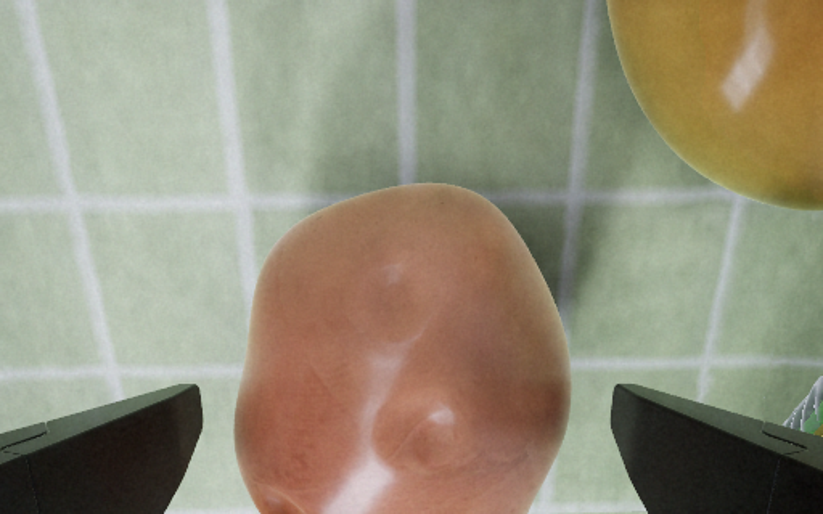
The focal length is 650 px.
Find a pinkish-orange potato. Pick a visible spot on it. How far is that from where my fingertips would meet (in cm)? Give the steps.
Where the fingertips would meet: pixel (406, 399), depth ~ 13.9 cm
Pinkish-orange potato: pixel (452, 386), depth ~ 10.0 cm
Ahead = object depth - fingertip depth = 10.0 - 13.9 = -3.9 cm
Right of the fingertips ~ 0.7 cm
Down from the fingertips ~ -1.0 cm
Straight-line distance = sqrt(ahead**2 + right**2 + down**2) = sqrt((-3.9)**2 + 0.7**2 + (-1.0)**2) = 4.1 cm
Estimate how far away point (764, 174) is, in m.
0.106
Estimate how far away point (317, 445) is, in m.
0.107
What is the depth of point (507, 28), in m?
0.138
